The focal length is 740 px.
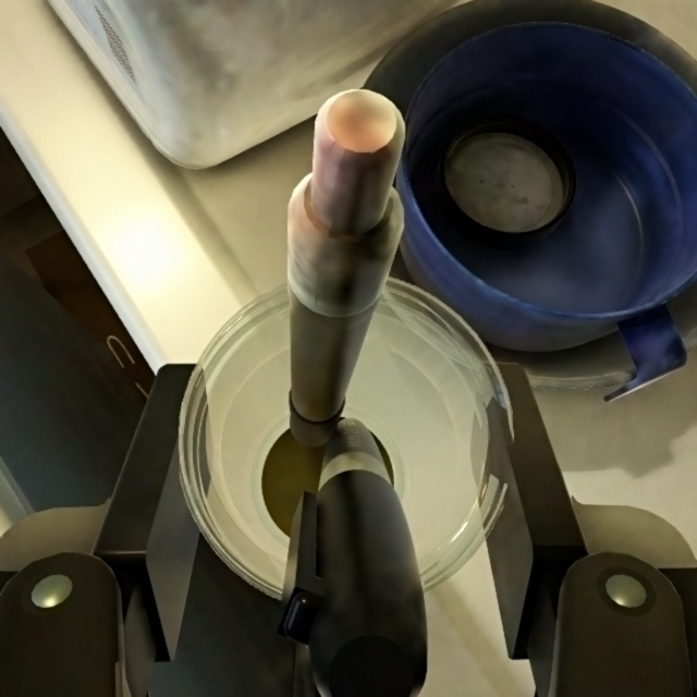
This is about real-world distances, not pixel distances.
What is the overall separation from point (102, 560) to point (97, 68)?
26.2 cm

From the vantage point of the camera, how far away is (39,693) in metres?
0.065

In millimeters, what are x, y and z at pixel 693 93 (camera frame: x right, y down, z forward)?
(113, -84, 242)

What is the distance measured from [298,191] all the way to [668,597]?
0.174 feet

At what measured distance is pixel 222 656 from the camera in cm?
57.3

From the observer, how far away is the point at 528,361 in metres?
0.264

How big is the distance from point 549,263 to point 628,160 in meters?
0.051

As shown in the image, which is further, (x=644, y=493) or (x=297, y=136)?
(x=297, y=136)

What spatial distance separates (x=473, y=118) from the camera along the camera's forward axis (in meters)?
0.282

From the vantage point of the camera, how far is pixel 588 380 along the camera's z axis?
230 mm

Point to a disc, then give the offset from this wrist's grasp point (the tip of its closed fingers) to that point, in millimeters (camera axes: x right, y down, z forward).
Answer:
(505, 156), offset (60, -82, 160)

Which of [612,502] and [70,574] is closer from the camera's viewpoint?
[70,574]

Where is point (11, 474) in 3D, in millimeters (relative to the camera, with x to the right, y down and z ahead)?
(-173, 64, 377)

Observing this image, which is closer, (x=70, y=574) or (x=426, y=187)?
(x=70, y=574)

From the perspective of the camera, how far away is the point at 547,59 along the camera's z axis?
26.1 centimetres

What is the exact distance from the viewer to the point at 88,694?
2.54 inches

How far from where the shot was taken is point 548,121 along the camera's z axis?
28.7 centimetres

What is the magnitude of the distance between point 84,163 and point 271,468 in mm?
168

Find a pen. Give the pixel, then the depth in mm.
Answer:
(358, 229), 60 mm
